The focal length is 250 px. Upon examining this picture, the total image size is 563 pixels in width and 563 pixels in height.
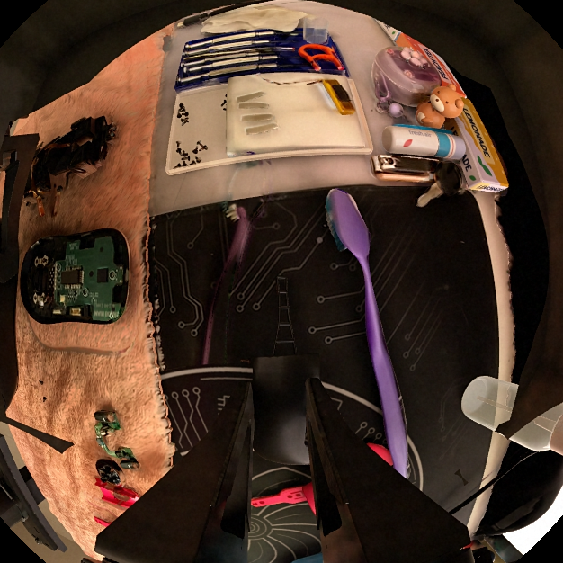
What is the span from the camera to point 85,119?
11.6cm

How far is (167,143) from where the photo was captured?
5.30 inches

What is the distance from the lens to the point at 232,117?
0.121 meters

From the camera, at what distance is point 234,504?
0.209ft

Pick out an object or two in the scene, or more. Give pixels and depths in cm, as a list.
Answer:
- purple toothbrush (351,234): 11.1 cm
- clear purple container (412,68): 10.8 cm
- black scroll wheel (110,473): 10.5 cm
- black cover (282,446): 9.6 cm

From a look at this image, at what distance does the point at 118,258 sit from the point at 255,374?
0.323 feet

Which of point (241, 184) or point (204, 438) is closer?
point (204, 438)

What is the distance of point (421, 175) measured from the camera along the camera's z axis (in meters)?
0.128

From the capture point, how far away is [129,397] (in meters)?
0.117

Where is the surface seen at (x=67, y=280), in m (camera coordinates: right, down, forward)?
(-0.128, -0.001, 0.112)

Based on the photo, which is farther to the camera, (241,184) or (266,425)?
(241,184)

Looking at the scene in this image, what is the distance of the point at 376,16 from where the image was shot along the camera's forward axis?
0.027 feet

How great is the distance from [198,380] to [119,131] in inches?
6.87

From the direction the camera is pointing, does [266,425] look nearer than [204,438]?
No

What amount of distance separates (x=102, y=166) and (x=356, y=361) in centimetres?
20.4

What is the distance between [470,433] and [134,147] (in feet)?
1.003

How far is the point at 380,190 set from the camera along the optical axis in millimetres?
131

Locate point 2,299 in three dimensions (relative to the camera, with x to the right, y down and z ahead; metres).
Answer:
(-0.153, 0.010, 0.076)
